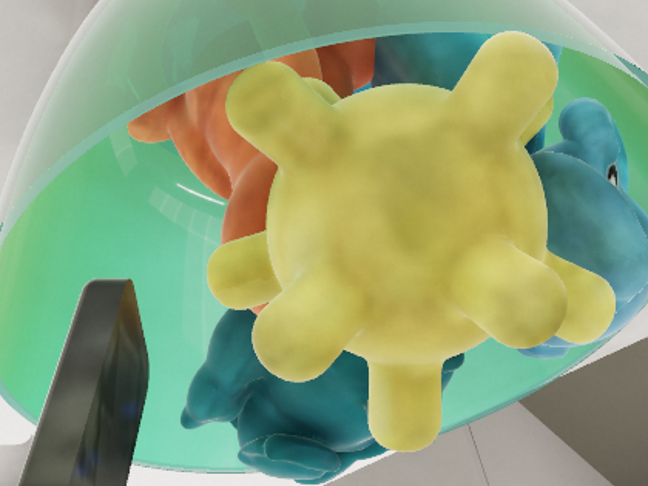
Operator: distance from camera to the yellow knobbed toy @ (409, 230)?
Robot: Depth: 5.8 inches.
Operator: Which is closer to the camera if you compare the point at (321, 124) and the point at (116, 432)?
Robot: The point at (116, 432).
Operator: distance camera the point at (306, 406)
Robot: It's 8.9 inches away.
